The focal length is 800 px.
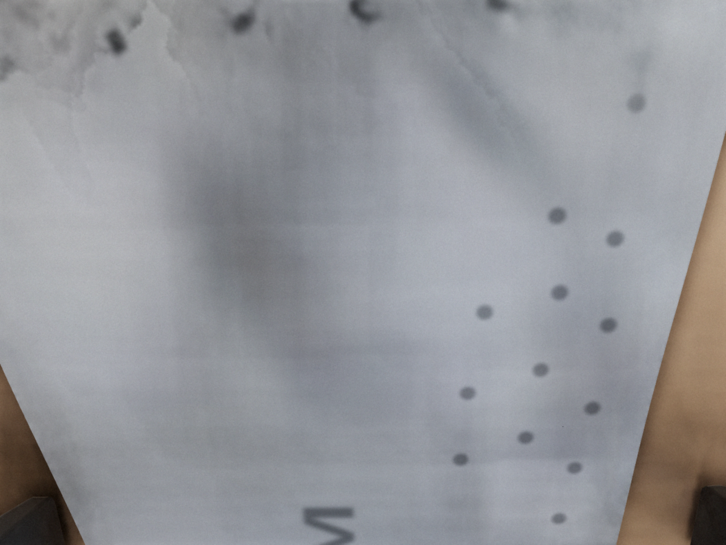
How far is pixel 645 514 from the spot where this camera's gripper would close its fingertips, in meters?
0.039

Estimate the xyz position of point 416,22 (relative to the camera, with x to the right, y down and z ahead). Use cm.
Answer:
(0.5, -2.4, 7.6)

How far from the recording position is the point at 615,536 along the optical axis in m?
0.103

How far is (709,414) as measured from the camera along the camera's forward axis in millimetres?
107

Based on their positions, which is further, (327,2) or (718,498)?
(718,498)

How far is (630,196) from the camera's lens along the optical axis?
0.083 meters

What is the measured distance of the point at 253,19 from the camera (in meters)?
0.076

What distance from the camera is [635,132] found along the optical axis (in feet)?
0.262

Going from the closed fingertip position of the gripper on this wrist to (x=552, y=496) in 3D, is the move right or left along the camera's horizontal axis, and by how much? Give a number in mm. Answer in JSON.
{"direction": "right", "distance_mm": 22}

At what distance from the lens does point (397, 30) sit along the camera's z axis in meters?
0.076

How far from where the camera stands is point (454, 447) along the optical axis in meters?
0.097

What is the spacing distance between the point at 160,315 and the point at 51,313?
0.040ft

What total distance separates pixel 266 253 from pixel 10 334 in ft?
0.103

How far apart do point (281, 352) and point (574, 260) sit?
1.35 inches

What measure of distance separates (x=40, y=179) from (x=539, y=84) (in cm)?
5.2

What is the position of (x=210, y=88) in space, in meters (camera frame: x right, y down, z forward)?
(-0.015, -0.018, 0.079)

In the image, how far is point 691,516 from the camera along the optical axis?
4.49 inches

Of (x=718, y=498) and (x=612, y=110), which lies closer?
(x=612, y=110)

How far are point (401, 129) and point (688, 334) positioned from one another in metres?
0.049

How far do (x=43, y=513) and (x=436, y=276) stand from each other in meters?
0.063

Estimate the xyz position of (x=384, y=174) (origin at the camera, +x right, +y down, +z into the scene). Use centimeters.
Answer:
(0.2, -1.0, 8.2)

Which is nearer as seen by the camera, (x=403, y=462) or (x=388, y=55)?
(x=388, y=55)

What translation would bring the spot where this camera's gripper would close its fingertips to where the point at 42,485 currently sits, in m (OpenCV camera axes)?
(-0.047, -0.006, 0.000)

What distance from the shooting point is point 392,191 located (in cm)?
8.3
